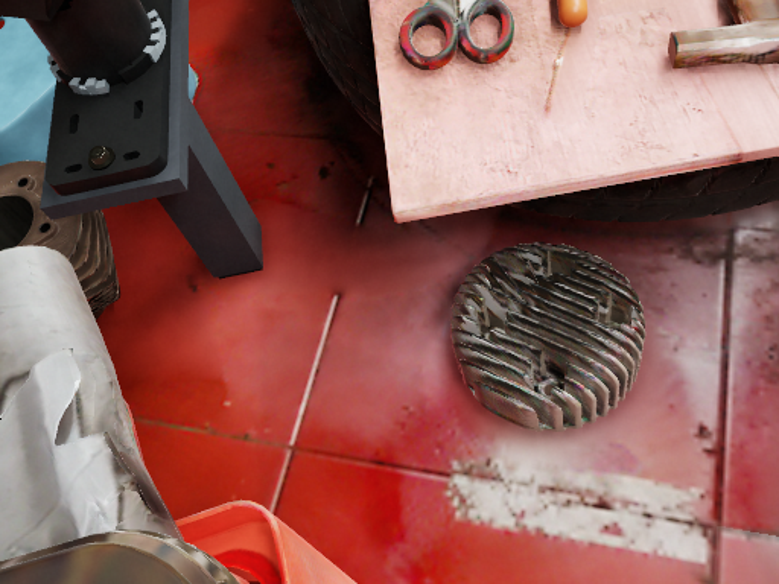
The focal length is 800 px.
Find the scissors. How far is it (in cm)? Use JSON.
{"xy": [466, 12], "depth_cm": 46.6}
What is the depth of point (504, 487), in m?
0.560
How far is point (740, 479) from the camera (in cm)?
53.2
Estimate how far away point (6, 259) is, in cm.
33.3
